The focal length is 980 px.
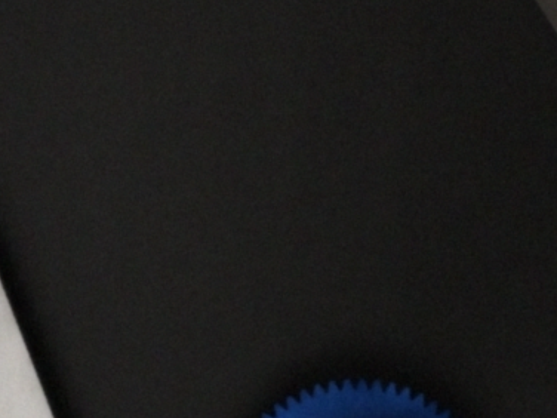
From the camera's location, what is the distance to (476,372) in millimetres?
223

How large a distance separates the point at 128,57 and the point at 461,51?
0.08 m

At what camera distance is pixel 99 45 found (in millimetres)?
241

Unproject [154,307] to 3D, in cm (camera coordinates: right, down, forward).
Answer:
(-2.8, 2.3, 22.6)

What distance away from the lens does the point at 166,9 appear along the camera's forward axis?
0.24 m

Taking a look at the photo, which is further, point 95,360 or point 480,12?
point 480,12

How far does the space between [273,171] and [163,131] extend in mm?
28

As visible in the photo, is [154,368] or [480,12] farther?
[480,12]

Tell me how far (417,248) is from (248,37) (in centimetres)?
6.6

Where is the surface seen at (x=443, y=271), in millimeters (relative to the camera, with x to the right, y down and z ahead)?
(38, 15, 229)

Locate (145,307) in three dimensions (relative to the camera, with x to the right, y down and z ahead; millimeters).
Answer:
(-31, 23, 226)

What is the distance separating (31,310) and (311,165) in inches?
2.90

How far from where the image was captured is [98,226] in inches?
9.06

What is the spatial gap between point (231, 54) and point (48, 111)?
0.154ft

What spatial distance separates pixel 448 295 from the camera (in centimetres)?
22.7

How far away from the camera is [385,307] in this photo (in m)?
0.23

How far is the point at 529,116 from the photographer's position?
0.781 feet

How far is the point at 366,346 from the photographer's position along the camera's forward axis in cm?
22.4

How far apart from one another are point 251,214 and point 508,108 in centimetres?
6.8

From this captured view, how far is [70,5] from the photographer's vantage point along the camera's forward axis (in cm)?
24.4
